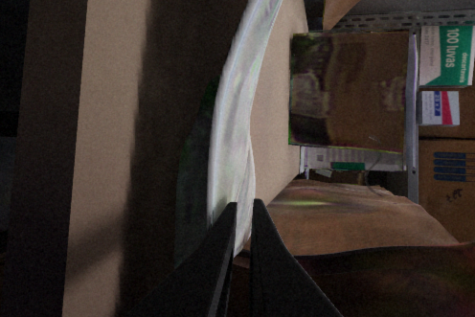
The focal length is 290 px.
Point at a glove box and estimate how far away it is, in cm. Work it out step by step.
Position in the image: (441, 44)
Opposite edges: (448, 26), (448, 88)
Size in pixels = 88 - 26 = 62 px
Actual size ≈ 17.8 cm
Depth = focal length × actual size / size in pixels = 290 × 17.8 / 62 = 83.3 cm
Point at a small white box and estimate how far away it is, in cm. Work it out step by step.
Position in the image: (441, 113)
Opposite edges: (439, 90), (439, 126)
Size in pixels = 126 - 90 = 36 px
Actual size ≈ 9.9 cm
Depth = focal length × actual size / size in pixels = 290 × 9.9 / 36 = 79.8 cm
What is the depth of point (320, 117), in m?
0.455
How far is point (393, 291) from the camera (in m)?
0.164
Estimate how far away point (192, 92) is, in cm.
13.6
